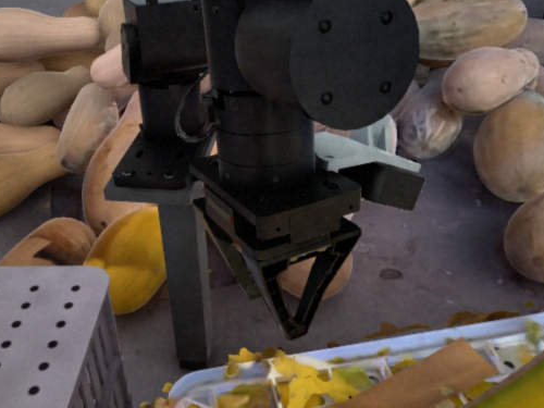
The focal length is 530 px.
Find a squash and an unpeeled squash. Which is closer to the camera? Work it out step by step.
Squash: at (15, 27), depth ≈ 118.8 cm
Unpeeled squash: at (465, 89), depth ≈ 101.9 cm
Depths: 101.9 < 118.8
Closer: unpeeled squash
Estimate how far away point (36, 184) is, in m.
1.045
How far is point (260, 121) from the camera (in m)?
0.273
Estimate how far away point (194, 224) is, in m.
0.588
